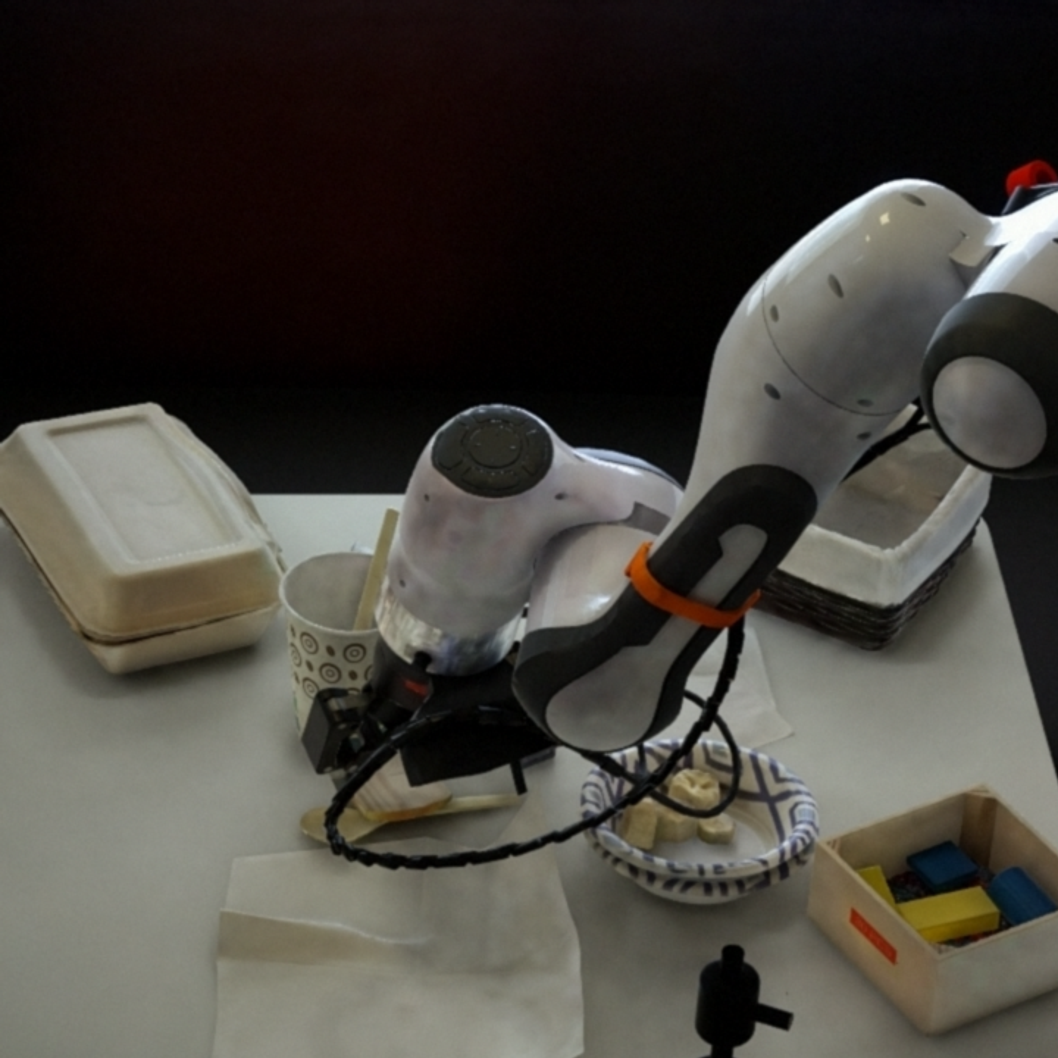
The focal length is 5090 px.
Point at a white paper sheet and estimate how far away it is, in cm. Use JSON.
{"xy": [494, 935], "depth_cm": 316.4}
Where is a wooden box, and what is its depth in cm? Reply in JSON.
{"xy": [867, 939], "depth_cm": 315.2}
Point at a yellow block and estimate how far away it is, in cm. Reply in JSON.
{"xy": [952, 910], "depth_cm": 319.0}
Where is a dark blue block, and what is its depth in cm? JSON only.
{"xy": [952, 863], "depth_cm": 322.6}
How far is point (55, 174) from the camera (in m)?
3.96
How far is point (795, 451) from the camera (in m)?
2.85
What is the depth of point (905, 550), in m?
3.38
